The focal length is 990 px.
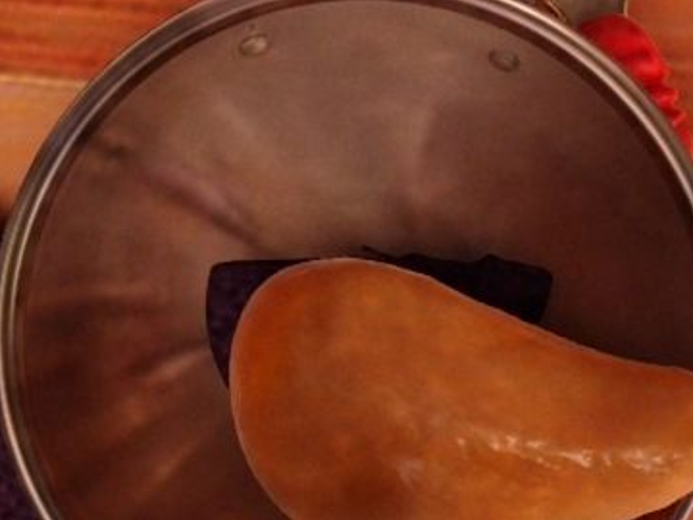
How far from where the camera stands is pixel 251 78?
0.472 ft

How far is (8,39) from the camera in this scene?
0.546 ft

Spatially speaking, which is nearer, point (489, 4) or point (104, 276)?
point (489, 4)

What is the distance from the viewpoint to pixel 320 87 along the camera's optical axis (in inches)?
5.87

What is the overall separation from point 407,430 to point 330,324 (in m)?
0.017

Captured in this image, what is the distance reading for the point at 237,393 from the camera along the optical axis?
0.138 m

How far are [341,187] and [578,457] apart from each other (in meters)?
0.062

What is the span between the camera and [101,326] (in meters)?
0.150

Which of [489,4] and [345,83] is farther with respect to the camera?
[345,83]

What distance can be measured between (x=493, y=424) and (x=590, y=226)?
0.043 meters

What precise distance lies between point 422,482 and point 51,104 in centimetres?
9.2

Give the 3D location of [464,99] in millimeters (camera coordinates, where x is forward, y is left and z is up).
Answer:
(148, -18, 24)

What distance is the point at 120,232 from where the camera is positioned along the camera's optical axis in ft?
0.487

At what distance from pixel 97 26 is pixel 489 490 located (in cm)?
10.0

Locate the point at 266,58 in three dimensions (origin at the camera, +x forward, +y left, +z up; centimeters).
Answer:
(14.1, 1.1, 2.9)

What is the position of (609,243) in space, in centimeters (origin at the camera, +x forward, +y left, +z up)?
(14.9, -4.0, 0.2)

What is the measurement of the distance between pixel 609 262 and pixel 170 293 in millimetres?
69

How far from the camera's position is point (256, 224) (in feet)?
0.529

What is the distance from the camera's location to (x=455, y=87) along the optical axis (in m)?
0.147

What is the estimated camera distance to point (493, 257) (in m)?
0.159
